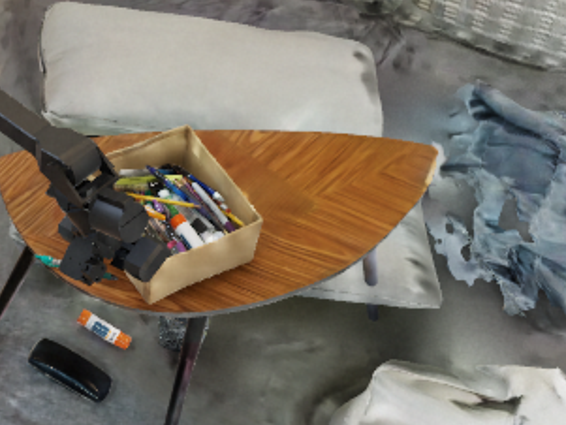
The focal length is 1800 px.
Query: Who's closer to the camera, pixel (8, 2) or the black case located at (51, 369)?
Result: black case located at (51, 369)
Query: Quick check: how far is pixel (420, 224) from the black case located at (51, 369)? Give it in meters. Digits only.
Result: 0.80
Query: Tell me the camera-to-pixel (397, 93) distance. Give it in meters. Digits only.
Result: 3.90
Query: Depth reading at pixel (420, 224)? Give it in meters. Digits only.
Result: 3.55
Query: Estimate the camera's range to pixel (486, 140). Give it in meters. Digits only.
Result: 3.83
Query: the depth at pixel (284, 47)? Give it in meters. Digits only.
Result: 3.62
